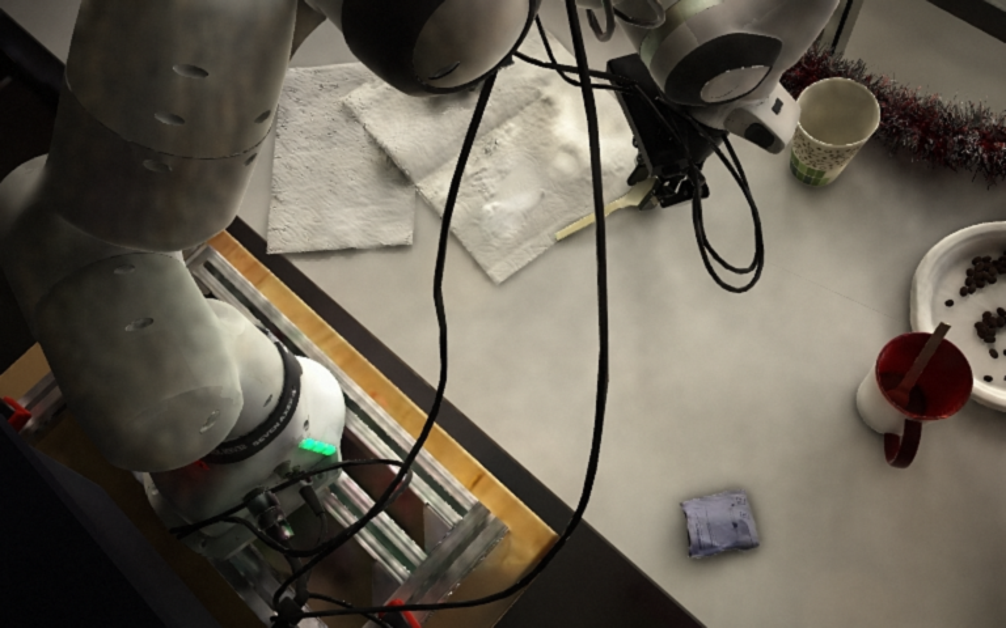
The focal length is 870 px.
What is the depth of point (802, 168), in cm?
101.0
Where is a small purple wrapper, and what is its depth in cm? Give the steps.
Location: (718, 530)
Opposite edges: (687, 529), (752, 518)
Span in pixels = sqrt((752 - 687)^2 + (529 - 518)^2) = 66 px
Actual span ≈ 7.1 cm
Depth = focal length * actual span / span in pixels = 870 * 7.1 / 66 = 93.6 cm
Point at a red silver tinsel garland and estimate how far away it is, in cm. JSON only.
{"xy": [892, 111], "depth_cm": 102.3}
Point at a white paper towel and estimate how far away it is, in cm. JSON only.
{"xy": [316, 168], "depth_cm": 113.0}
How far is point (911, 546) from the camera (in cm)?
88.8
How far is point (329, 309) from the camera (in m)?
2.06
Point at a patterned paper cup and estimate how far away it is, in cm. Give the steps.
Location: (854, 110)
Opposite edges: (790, 169), (861, 83)
Span in pixels = sqrt((861 - 790)^2 + (169 - 83)^2) = 112 px
Actual span ≈ 12.7 cm
Depth = focal length * actual span / span in pixels = 870 * 12.7 / 112 = 98.7 cm
